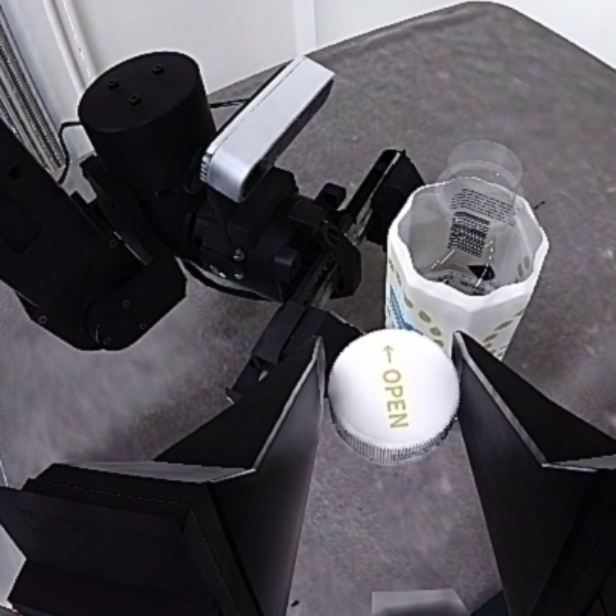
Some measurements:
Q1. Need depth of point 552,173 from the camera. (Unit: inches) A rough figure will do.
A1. 17 inches.

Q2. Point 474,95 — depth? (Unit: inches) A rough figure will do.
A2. 20 inches.

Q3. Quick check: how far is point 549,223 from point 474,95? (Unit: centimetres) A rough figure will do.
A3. 19 centimetres.

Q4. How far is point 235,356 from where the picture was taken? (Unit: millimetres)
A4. 371 millimetres.

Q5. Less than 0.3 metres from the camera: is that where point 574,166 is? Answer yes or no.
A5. No.

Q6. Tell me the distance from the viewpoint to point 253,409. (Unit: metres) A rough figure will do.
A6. 0.09 metres.

